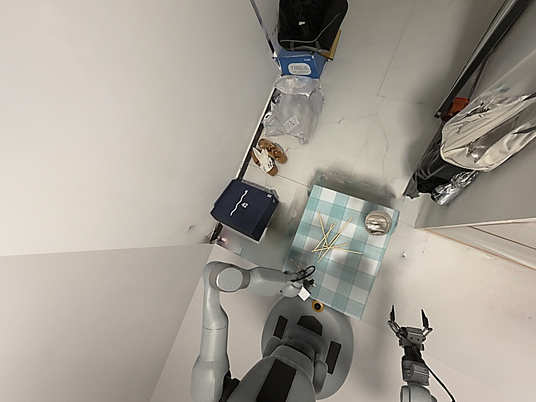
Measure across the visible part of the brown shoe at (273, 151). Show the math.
True span ≈ 28.9 cm
Endpoints: (259, 140), (286, 161)
Apparent span = √((286 - 259)² + (161 - 140)²) = 34 px
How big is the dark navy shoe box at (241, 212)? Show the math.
True span ≈ 35.9 cm
Endpoints: (233, 229), (254, 187)
Apparent span = √((254 - 233)² + (229 - 187)²) = 47 px
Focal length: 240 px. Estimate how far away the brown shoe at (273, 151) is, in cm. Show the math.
Distance from the camera = focal length · true span / apparent span = 240 · 28.9 / 34 = 204.0 cm
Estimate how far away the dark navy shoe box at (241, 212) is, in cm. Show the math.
Distance from the camera = focal length · true span / apparent span = 240 · 35.9 / 47 = 183.3 cm
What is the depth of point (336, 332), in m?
1.417
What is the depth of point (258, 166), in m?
1.952
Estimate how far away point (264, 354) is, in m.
1.059
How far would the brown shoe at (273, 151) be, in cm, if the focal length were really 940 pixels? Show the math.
Distance from the camera = focal length · true span / apparent span = 940 · 28.9 / 34 = 799.0 cm
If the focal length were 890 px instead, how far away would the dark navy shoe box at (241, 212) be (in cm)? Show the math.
Distance from the camera = focal length · true span / apparent span = 890 · 35.9 / 47 = 679.8 cm
